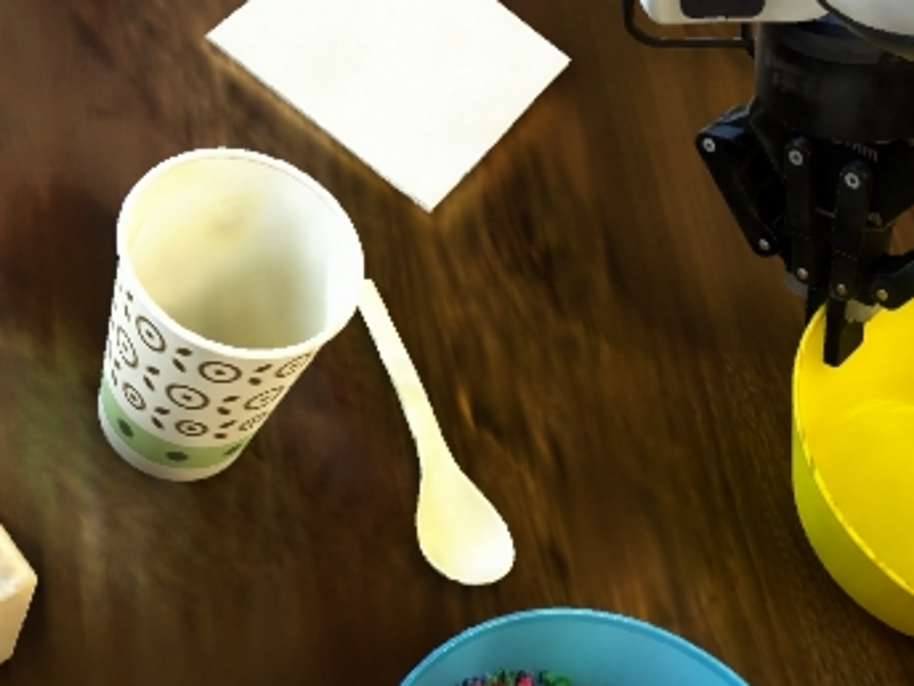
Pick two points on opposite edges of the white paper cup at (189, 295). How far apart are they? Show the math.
True size ≈ 8.1 cm
Endpoints: (116, 235), (294, 381)
Size in the image = sqrt((294 - 116)^2 + (381 - 235)^2) = 230 px
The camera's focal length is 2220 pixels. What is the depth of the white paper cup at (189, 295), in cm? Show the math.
Depth = focal length * true size / size in the image = 2220 * 8.1 / 230 = 78.2 cm
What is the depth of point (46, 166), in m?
0.902
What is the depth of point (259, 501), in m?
0.841
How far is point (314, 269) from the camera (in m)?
0.808
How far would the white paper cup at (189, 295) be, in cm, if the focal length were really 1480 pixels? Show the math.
Depth = focal length * true size / size in the image = 1480 * 8.1 / 230 = 52.1 cm
